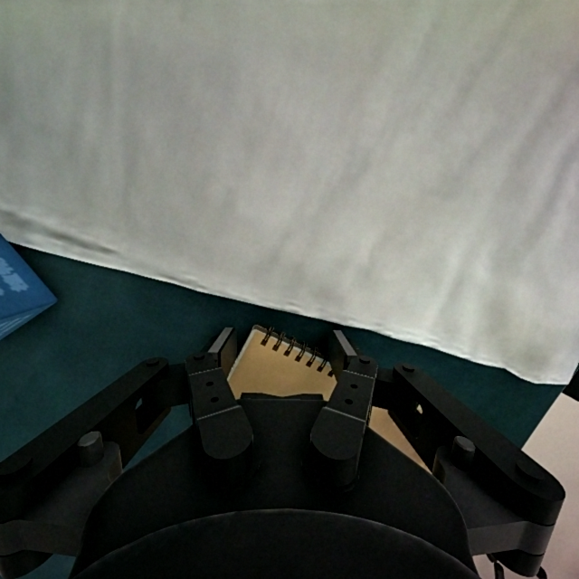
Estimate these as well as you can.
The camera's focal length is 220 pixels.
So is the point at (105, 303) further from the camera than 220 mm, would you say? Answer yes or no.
No.
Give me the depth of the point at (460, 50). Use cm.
11.9
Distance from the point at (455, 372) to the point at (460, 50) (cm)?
19.6
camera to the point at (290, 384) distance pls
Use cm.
15.2
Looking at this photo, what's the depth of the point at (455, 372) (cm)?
16.6
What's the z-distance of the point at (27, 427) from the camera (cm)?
16.3
